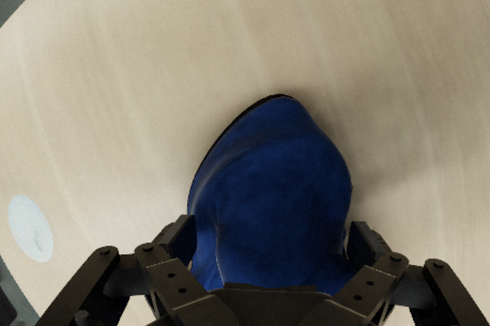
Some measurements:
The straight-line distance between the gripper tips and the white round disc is 235 mm.
